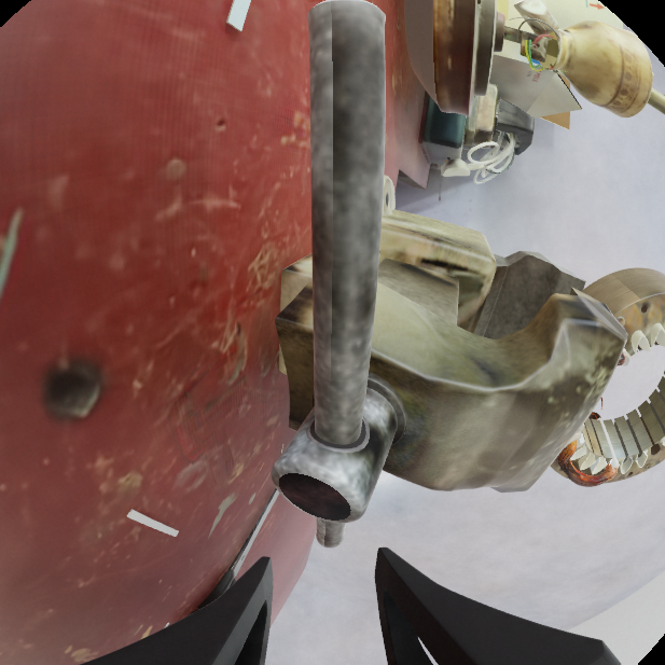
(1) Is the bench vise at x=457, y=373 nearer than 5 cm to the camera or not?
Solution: No
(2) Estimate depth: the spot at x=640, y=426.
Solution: About 13.6 cm
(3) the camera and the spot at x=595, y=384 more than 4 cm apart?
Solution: Yes
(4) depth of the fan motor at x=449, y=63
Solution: About 17.2 cm
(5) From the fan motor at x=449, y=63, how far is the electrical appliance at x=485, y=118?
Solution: About 24.9 cm
